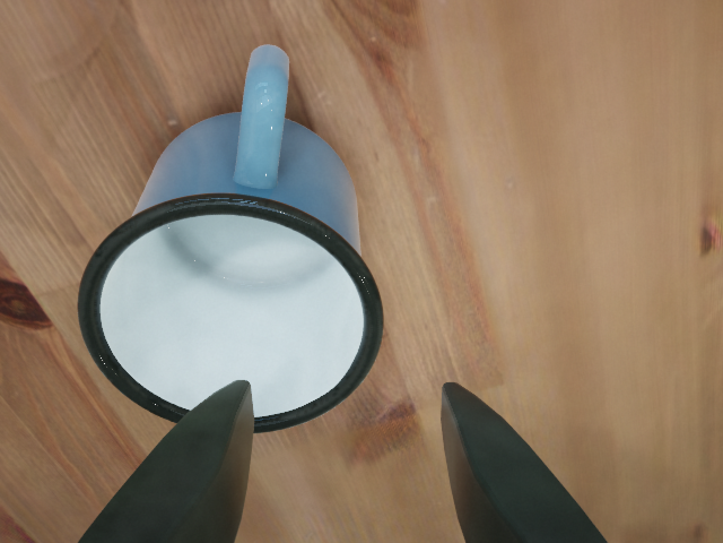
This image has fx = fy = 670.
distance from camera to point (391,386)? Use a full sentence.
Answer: The depth of point (391,386) is 33.1 cm.
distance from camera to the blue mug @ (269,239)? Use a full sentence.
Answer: The depth of the blue mug @ (269,239) is 27.8 cm.
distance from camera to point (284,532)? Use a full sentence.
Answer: The depth of point (284,532) is 39.4 cm.
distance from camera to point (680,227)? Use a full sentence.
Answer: The depth of point (680,227) is 28.6 cm.
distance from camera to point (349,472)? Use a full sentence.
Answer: The depth of point (349,472) is 36.6 cm.
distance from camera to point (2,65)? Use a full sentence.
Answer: The depth of point (2,65) is 23.5 cm.
